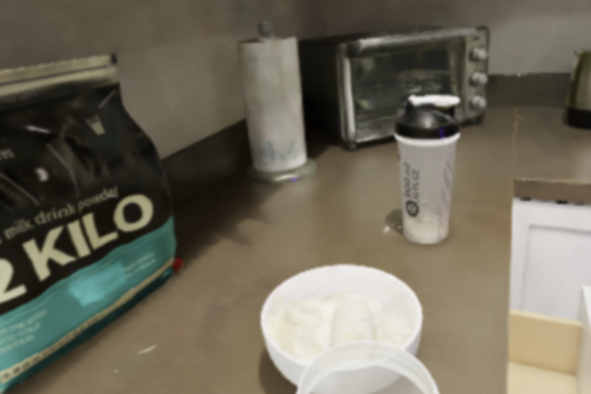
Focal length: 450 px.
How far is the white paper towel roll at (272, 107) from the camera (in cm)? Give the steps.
Physical size: about 28.1 cm
Edge pixels: (266, 39), (279, 170)
Size in pixels = sqrt((279 - 266)^2 + (170 - 39)^2) = 132 px
Distance from the camera = focal length * physical size / size in pixels = 450 * 28.1 / 132 = 95.8 cm
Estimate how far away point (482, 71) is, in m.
1.231
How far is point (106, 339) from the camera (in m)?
0.552
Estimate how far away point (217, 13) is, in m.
1.020
